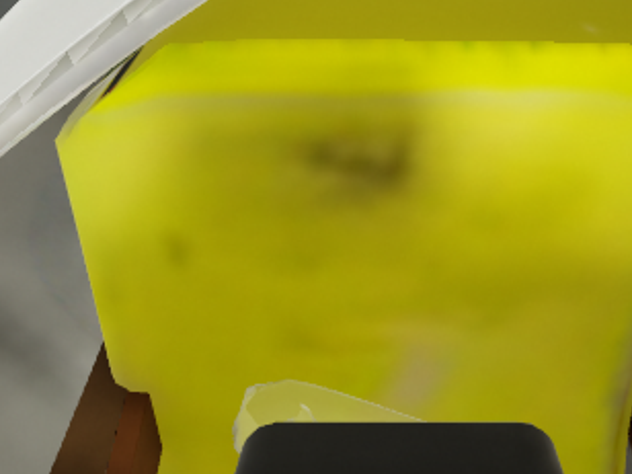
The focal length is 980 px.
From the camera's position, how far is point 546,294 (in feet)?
0.384

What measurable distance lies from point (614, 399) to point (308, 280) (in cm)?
4.6

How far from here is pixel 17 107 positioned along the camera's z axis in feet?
0.257

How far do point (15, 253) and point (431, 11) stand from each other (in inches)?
4.92

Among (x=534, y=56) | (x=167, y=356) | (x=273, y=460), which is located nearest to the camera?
(x=273, y=460)

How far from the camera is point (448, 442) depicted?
70mm

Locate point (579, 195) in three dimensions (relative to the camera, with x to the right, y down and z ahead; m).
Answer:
(0.029, -0.005, 0.106)

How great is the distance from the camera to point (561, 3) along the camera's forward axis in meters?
0.102

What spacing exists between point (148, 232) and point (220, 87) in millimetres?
22

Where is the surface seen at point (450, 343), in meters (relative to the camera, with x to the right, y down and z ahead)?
(0.017, 0.013, 0.123)

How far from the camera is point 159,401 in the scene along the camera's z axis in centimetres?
13.5

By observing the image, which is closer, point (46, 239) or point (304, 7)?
point (304, 7)

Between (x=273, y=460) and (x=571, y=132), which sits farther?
(x=571, y=132)

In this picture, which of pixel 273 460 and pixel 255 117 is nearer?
pixel 273 460

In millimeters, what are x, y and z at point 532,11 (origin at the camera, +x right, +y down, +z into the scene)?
(22, -23, 101)

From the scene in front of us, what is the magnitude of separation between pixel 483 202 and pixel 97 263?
1.80 inches

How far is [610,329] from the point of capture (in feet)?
0.396

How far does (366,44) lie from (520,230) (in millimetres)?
29

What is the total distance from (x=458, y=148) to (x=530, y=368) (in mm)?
38

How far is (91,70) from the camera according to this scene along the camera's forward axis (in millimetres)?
76

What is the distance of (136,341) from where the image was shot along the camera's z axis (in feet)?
0.416

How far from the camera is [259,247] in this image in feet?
0.372

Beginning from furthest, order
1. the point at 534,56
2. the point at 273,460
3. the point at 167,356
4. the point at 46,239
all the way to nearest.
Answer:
the point at 46,239 > the point at 167,356 > the point at 534,56 > the point at 273,460
